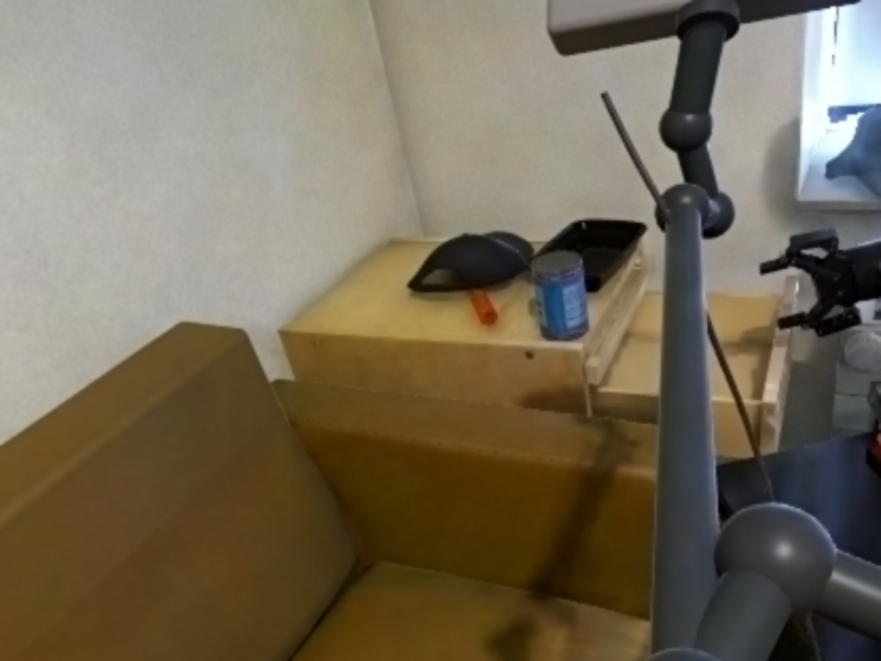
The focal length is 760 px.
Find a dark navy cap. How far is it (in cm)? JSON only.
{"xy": [488, 261], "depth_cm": 127.3}
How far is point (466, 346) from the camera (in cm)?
118.1
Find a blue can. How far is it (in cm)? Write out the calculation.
Position in the image: (547, 274)
Endpoints: (554, 252), (567, 340)
Apparent size = sqrt((567 - 554)**2 + (340 - 252)**2) = 89 px
True size ~ 13.1 cm
Depth = focal length * true size / apparent size = 760 * 13.1 / 89 = 111.9 cm
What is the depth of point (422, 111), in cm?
154.3
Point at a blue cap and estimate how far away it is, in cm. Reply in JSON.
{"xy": [877, 143], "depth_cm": 129.8}
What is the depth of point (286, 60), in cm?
128.5
